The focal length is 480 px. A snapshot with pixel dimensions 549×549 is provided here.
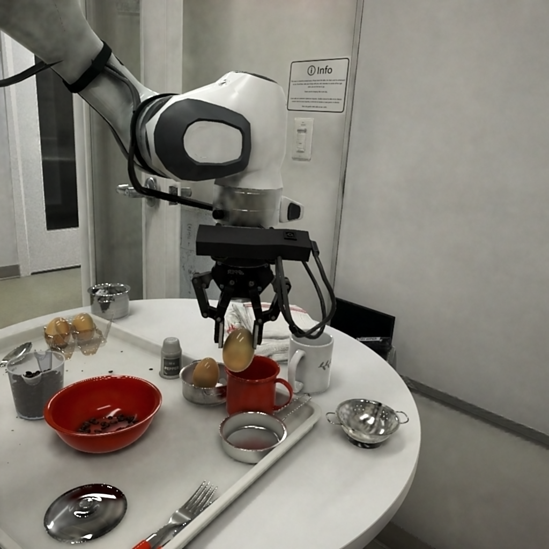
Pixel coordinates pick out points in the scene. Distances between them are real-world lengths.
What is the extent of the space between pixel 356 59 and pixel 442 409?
3.080 ft

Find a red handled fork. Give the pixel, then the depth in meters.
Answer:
[178,518], 0.569 meters

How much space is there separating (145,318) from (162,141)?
748 mm

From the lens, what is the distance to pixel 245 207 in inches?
22.87

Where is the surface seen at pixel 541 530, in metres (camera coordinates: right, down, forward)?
(0.631, 0.604, 1.131)

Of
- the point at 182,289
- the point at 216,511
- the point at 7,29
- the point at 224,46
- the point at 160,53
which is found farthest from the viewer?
the point at 182,289

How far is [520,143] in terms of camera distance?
1020mm

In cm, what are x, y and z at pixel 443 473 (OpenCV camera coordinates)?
(45.3, 53.1, 128.2)

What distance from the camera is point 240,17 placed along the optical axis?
1.50m

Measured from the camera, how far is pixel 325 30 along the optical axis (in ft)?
4.29

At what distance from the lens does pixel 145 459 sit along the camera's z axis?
0.67 meters

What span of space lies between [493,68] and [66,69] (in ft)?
2.92

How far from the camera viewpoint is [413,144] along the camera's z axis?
1180mm

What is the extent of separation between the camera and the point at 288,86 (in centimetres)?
142.1

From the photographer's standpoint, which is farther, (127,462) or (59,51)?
(127,462)

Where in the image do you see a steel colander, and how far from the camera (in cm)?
[366,423], 78.0 cm

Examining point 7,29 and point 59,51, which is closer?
point 7,29

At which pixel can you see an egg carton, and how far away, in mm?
(98, 324), 853 mm

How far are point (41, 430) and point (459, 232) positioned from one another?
0.95m

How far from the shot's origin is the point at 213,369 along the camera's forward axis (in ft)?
2.70

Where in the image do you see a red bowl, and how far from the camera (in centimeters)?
(137,402), 76.7 centimeters
